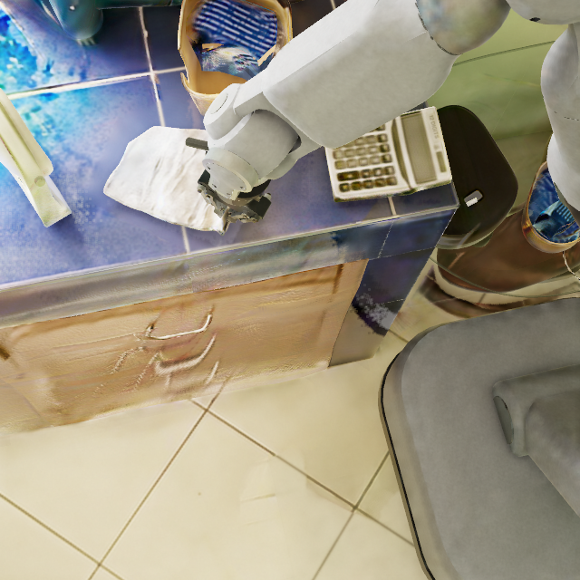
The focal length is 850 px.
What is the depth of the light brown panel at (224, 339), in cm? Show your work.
Real size ≈ 63.6 cm
Edges: (5, 381), (344, 317)
Apparent size = √((344 - 5)² + (381 - 317)²) = 345 px
Distance from the camera = focal length × real size / apparent size = 850 × 63.6 / 345 = 156.7 cm
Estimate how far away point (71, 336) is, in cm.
134.7
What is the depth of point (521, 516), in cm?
165.4
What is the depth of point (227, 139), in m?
0.83
